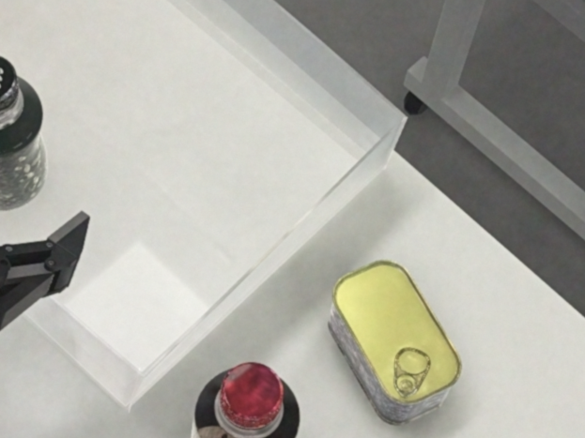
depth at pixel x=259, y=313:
120 centimeters.
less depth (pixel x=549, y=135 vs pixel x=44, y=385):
Pixel x=44, y=385.
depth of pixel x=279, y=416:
106 centimeters.
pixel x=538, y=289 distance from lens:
123 centimeters.
